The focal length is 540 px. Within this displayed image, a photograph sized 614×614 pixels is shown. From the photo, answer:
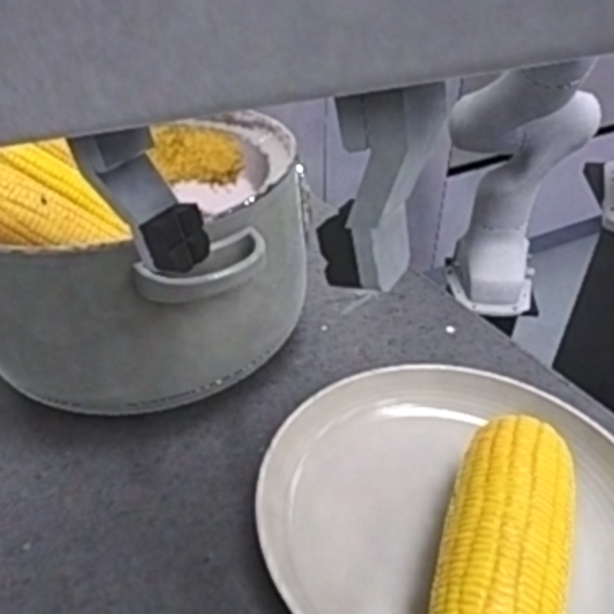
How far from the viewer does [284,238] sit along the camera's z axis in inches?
13.50

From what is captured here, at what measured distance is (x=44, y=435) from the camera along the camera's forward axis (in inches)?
13.40

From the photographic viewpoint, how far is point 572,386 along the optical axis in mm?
376

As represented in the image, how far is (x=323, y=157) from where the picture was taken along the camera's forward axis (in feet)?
4.65

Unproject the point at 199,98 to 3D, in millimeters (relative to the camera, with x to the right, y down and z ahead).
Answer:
(-23, -43, 115)

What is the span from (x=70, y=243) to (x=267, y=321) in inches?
5.17

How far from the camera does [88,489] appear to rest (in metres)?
0.31

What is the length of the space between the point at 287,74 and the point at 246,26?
11 millimetres

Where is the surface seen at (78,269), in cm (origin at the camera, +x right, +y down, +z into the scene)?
(-11.7, -1.9, 27.0)

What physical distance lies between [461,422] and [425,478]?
51mm

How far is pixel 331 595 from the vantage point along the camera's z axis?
253mm

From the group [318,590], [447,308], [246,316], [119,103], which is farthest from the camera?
[447,308]

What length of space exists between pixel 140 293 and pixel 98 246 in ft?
0.11

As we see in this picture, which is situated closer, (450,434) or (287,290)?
(450,434)

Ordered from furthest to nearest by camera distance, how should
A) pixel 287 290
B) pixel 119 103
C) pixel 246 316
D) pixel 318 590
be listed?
pixel 287 290
pixel 246 316
pixel 318 590
pixel 119 103

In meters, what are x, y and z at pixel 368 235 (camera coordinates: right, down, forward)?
(0.013, -0.015, 0.122)

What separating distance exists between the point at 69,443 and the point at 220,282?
168 millimetres

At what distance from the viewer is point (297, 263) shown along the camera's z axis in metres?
0.37

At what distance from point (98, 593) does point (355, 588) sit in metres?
0.13

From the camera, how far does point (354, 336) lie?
16.63 inches

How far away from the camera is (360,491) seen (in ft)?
0.99
